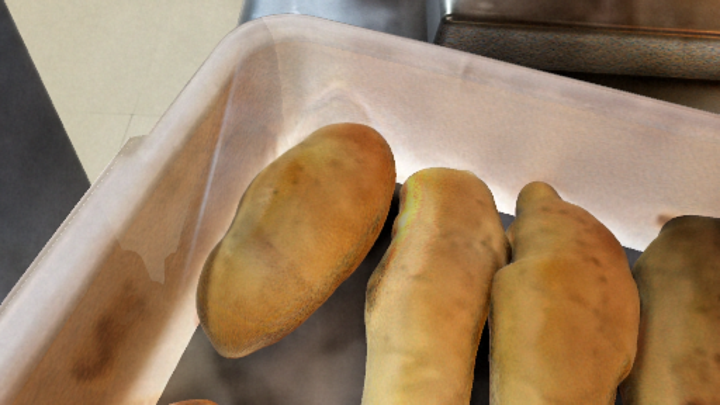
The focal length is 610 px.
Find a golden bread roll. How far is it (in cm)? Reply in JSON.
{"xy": [416, 363], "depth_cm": 25.1}
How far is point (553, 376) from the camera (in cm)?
24.4
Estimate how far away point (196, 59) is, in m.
1.800
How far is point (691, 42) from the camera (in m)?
0.395
